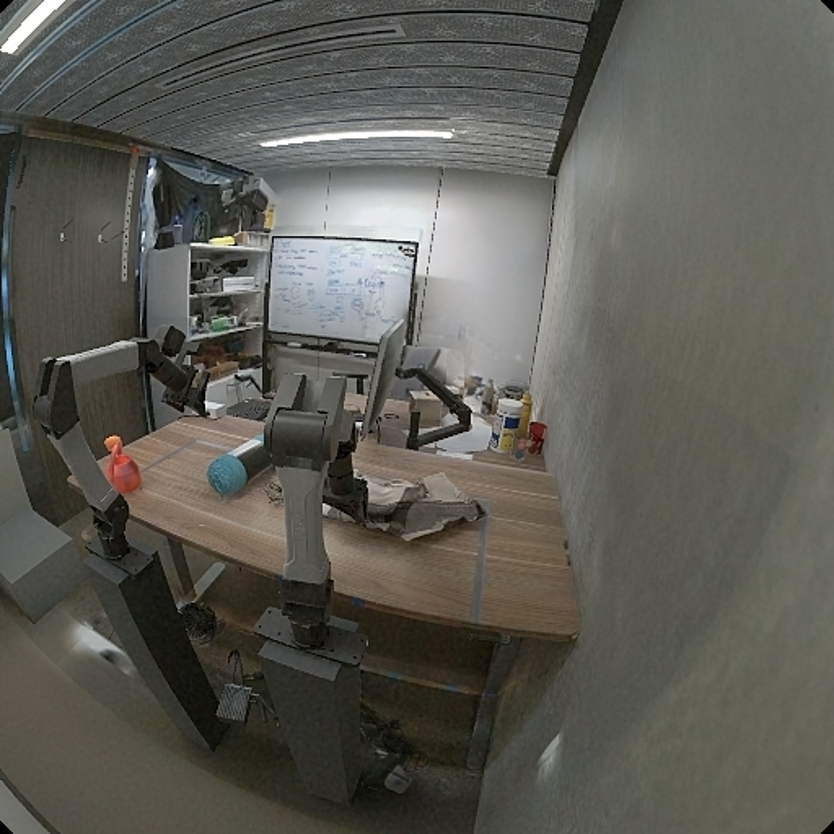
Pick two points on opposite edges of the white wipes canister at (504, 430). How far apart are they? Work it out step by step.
Physical size: about 22.4 cm
Edge pixels: (500, 452), (511, 399)
Size in pixels = sqrt((511 - 500)^2 + (452 - 399)^2) = 54 px
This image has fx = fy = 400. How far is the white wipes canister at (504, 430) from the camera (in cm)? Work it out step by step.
Depth = focal length * physical size / size in pixels = 400 * 22.4 / 54 = 165.9 cm
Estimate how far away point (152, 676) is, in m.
0.762
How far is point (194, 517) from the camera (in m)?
0.888
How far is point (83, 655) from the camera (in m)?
1.071
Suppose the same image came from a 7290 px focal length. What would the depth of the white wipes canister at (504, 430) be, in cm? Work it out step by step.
Depth = focal length * physical size / size in pixels = 7290 * 22.4 / 54 = 3024.0 cm
